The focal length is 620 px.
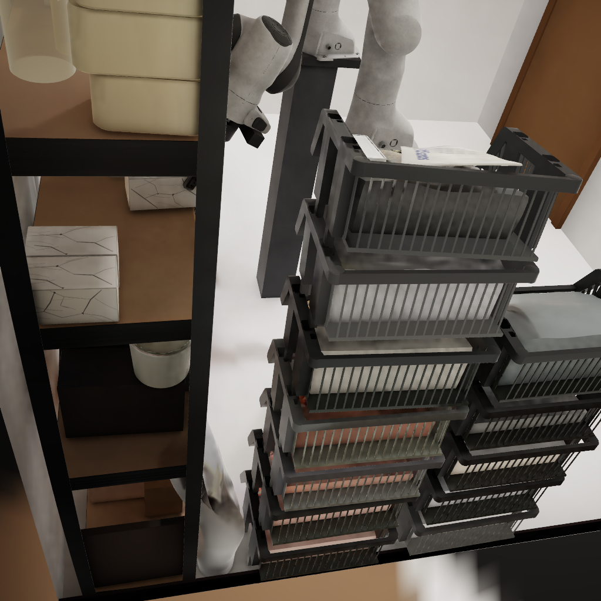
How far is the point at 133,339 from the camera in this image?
1.049 metres

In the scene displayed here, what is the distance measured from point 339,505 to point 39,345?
0.913 metres

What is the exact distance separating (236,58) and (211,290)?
42.1 centimetres

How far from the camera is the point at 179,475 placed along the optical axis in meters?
1.386

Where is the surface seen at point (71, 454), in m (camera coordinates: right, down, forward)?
(-0.492, 0.332, 1.339)

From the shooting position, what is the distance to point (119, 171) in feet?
2.700

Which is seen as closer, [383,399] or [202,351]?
[202,351]

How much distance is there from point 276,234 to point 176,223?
52.67 inches

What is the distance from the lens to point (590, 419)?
1.655 m

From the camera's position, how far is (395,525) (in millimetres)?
1776

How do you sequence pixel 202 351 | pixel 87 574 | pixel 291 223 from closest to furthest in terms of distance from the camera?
pixel 202 351 < pixel 87 574 < pixel 291 223

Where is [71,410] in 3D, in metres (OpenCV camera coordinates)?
(-0.477, 0.230, 1.298)

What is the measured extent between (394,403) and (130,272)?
635mm

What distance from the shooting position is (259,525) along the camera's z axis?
179.6cm

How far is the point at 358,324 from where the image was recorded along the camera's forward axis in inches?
47.01

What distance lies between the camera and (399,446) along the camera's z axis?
4.986 feet

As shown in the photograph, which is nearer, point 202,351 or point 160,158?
point 160,158
